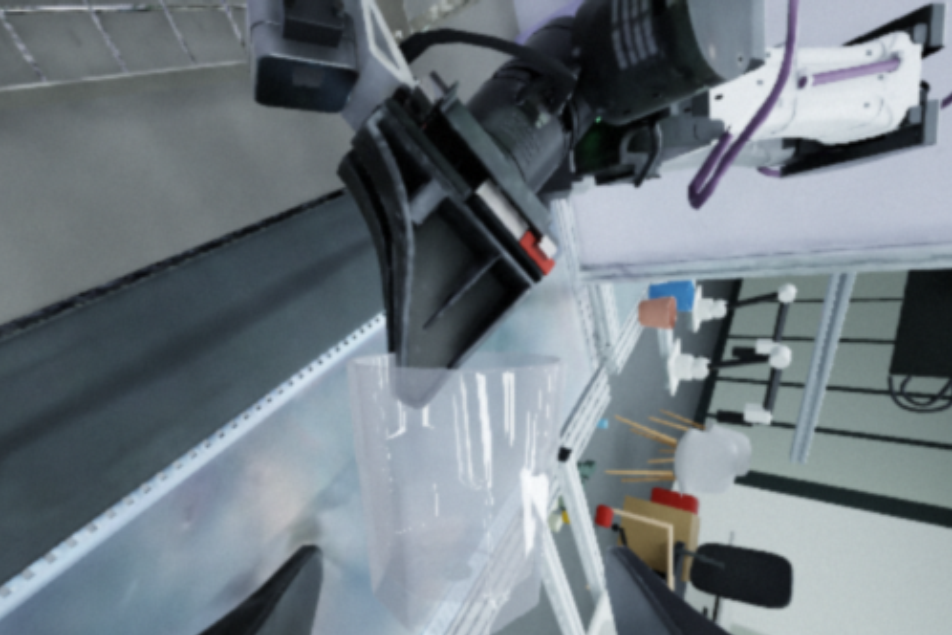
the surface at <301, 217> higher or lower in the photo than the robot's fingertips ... higher
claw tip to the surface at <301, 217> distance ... 32.5 cm
